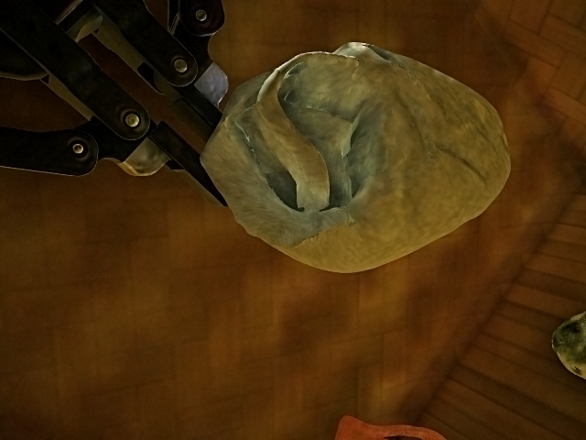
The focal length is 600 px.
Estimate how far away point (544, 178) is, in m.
0.364
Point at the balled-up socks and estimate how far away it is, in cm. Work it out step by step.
Location: (353, 170)
Opposite edges: (233, 215), (476, 92)
Span in the image = sqrt((476 - 233)^2 + (215 - 92)^2) = 272 px
True span: about 8.9 cm
Distance from the camera = focal length * true span / span in the image = 600 * 8.9 / 272 = 19.6 cm
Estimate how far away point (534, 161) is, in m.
0.358
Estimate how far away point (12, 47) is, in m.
0.180
